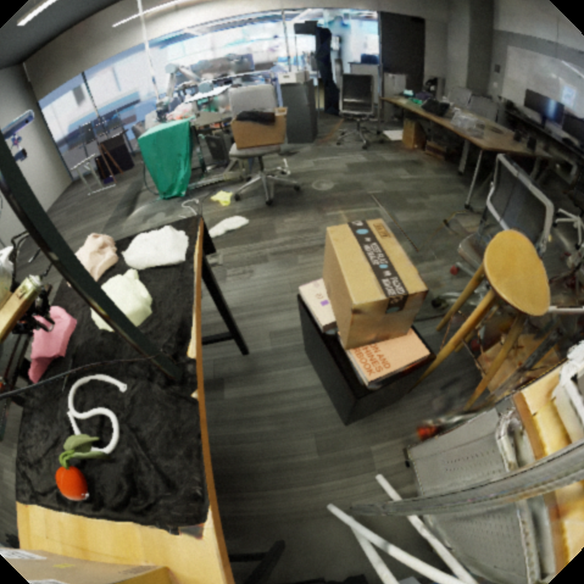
Tell me how far into the scene the stool at (505, 252) sits, measured from the camera. Roughly is fine. Say it as you would aloud. Answer: seventy-seven centimetres
Tell me how far into the scene the white tube at (368, 550) sits, measured from the camera. Roughly is fine. Say it as you would aloud. Answer: fifty-six centimetres
Tell me how far into the scene the metal rail at (488, 493) sits, measured from the camera. Roughly is fine. Say it as you would aloud. Answer: twenty-four centimetres
